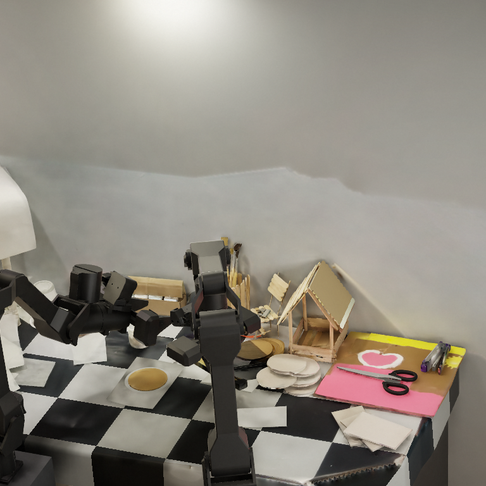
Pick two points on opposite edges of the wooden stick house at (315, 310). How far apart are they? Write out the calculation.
Actual size: about 13.4 cm
Opposite edges: (289, 300), (348, 323)
Size in pixels = sqrt((348 - 289)^2 + (323 - 300)^2) = 63 px
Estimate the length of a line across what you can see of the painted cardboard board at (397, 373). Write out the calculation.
Actual size: about 24.1 cm
Opposite edges: (334, 362), (452, 384)
Size in pixels = sqrt((452 - 334)^2 + (384 - 362)^2) = 120 px
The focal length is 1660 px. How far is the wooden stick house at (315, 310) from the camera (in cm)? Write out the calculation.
Depth = focal length * actual size / size in pixels = 1660 * 13.4 / 63 = 353.1 cm
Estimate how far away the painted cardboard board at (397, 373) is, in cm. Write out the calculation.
Depth = focal length * actual size / size in pixels = 1660 * 24.1 / 120 = 333.4 cm
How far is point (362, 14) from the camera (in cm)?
305.5
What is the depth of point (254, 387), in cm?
324.7
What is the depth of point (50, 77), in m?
3.357
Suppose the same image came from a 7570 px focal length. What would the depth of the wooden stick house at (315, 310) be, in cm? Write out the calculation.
Depth = focal length * actual size / size in pixels = 7570 * 13.4 / 63 = 1610.1 cm
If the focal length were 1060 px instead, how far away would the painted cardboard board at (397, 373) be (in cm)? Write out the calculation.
Depth = focal length * actual size / size in pixels = 1060 * 24.1 / 120 = 212.9 cm
